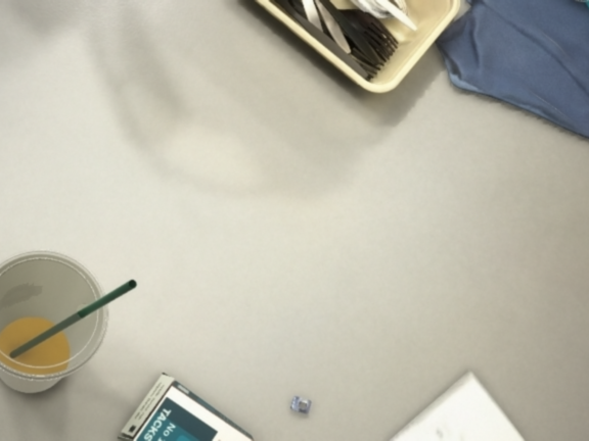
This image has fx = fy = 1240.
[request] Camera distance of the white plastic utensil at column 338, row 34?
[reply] Roughly 118.8 centimeters
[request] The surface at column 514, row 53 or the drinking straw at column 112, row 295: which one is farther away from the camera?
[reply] The surface at column 514, row 53
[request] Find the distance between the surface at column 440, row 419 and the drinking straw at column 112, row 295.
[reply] Roughly 38.4 centimeters
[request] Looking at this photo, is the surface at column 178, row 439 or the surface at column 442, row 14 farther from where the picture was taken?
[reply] The surface at column 442, row 14
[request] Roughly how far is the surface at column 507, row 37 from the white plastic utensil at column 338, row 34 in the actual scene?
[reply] Roughly 18.6 centimeters
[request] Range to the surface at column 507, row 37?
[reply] Roughly 125.4 centimeters
